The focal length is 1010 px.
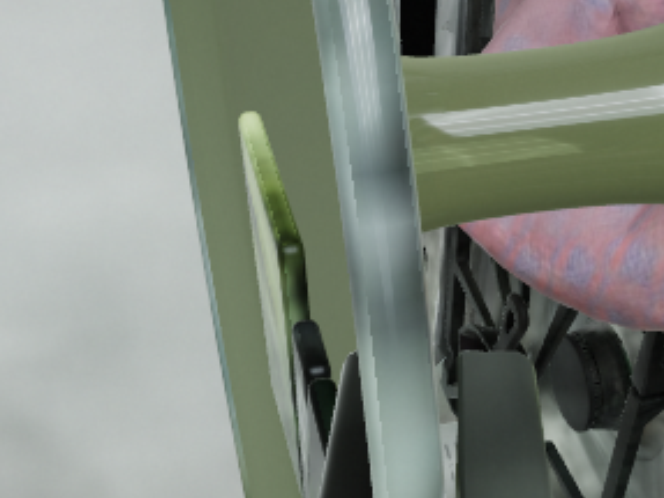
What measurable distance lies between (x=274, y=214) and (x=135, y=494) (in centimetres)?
85.9

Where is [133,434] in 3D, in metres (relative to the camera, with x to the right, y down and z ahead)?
(-0.174, 0.164, 0.909)

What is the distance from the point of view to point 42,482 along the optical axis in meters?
0.92

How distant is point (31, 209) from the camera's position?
2.417ft

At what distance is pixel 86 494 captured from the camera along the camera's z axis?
94.7 centimetres

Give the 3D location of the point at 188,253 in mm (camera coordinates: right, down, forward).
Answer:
(-108, 4, 793)

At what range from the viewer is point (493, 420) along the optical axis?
0.08m

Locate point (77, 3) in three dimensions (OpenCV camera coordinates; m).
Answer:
(-0.153, -0.148, 0.649)

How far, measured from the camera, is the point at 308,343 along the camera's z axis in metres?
0.14

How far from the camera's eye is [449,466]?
2.841 ft

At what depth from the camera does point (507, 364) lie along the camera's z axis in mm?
86

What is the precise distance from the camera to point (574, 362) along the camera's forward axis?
615mm

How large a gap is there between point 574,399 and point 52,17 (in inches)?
15.73

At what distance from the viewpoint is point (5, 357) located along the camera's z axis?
819mm
